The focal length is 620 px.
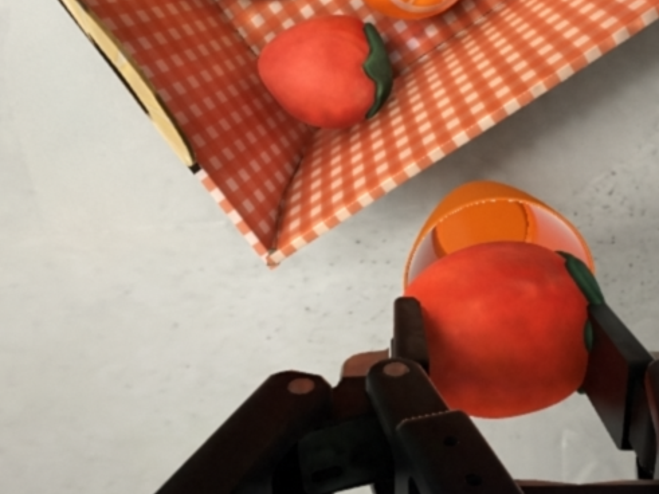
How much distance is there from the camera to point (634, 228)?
1.035 feet

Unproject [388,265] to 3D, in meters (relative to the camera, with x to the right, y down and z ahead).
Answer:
(0.034, 0.009, 0.344)

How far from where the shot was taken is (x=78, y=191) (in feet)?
1.171

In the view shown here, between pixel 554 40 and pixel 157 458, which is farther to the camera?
pixel 157 458

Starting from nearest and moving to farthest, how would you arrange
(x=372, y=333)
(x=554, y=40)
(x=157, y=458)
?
1. (x=554, y=40)
2. (x=372, y=333)
3. (x=157, y=458)

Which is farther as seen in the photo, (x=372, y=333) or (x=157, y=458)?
(x=157, y=458)

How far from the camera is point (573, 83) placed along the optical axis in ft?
0.968

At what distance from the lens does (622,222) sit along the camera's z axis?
12.41 inches

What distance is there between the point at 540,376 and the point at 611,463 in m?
0.264

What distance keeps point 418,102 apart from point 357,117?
0.030 m

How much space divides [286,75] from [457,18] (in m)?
0.091

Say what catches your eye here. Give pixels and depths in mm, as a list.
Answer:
- red fruit toy [490,361]: 149 mm

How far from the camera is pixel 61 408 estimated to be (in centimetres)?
41.1

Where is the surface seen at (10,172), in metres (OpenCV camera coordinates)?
(-0.177, -0.043, 0.359)

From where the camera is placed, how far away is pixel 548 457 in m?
0.371

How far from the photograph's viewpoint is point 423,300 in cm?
16.0

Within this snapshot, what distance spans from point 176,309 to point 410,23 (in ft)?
0.684

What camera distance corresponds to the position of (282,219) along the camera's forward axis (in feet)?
0.854
